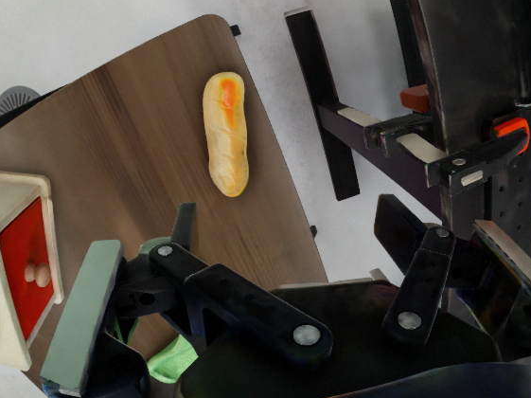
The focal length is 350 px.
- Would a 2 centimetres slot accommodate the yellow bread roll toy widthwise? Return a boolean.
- false
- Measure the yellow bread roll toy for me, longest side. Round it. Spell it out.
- ten centimetres
